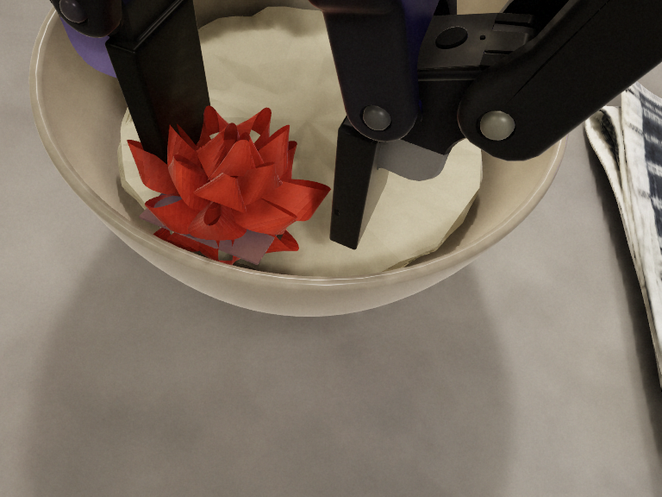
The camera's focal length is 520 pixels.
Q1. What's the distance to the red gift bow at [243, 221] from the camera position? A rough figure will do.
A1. approx. 12cm

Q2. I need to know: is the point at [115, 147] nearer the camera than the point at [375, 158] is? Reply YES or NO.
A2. NO

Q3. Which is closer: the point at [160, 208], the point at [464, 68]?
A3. the point at [464, 68]

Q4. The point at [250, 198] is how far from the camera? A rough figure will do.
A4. approx. 12cm

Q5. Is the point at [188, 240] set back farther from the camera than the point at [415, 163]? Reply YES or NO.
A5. YES

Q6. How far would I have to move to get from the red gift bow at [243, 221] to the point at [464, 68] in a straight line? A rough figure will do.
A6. approx. 6cm

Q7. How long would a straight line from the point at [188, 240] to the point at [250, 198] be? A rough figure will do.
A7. approx. 2cm

